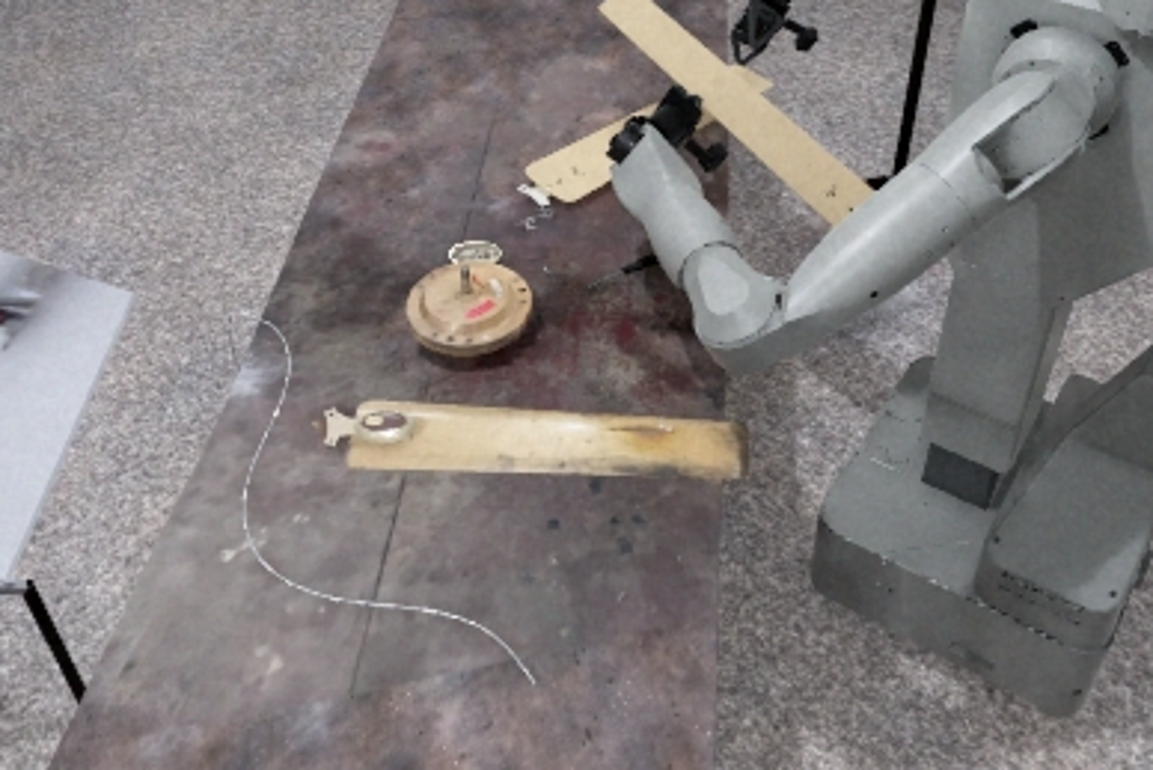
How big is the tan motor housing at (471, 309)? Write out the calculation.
Physical size ≈ 19.3 cm
Edge pixels: (407, 309), (531, 309)
Size in pixels = 531 - 407 = 124 px
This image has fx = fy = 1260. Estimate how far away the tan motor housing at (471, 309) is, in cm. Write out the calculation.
Depth = focal length * physical size / size in pixels = 1260 * 19.3 / 124 = 196.1 cm
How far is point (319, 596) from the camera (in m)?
1.626
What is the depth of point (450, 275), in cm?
199.1
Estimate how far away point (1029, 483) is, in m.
2.021
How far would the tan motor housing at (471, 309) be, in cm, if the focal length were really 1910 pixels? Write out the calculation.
Depth = focal length * physical size / size in pixels = 1910 * 19.3 / 124 = 297.3 cm
